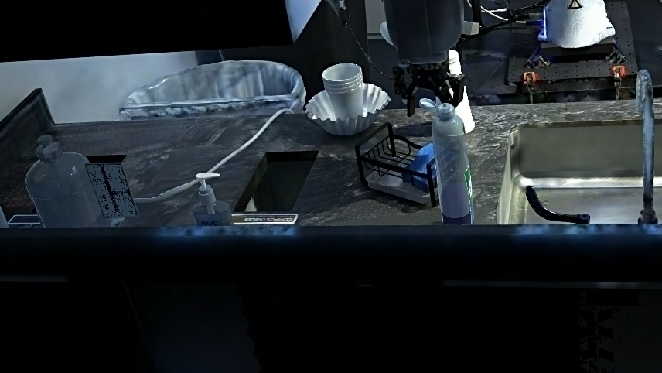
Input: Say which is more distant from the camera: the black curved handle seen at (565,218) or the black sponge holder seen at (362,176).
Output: Out of the black curved handle seen at (565,218) and the black sponge holder seen at (362,176), the one further from the camera is the black sponge holder.
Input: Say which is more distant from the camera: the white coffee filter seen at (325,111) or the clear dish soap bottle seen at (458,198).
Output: Out of the white coffee filter seen at (325,111) and the clear dish soap bottle seen at (458,198), the one further from the camera is the white coffee filter.
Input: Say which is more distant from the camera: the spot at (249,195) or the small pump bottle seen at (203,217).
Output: Out of the spot at (249,195) and the small pump bottle seen at (203,217), the one further from the camera is the spot at (249,195).
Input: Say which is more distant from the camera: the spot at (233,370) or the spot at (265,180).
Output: Out of the spot at (233,370) and the spot at (265,180), the one further from the camera is the spot at (265,180).
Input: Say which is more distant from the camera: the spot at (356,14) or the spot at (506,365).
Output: Out of the spot at (356,14) and the spot at (506,365), the one further from the camera is the spot at (356,14).
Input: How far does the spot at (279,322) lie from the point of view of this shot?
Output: Looking through the camera, the spot at (279,322) is about 1.74 m away.
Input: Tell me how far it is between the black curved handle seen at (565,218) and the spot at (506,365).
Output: The distance of the black curved handle seen at (565,218) from the spot at (506,365) is about 0.29 m.
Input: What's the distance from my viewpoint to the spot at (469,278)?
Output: From the lens, the spot at (469,278) is about 1.58 m away.
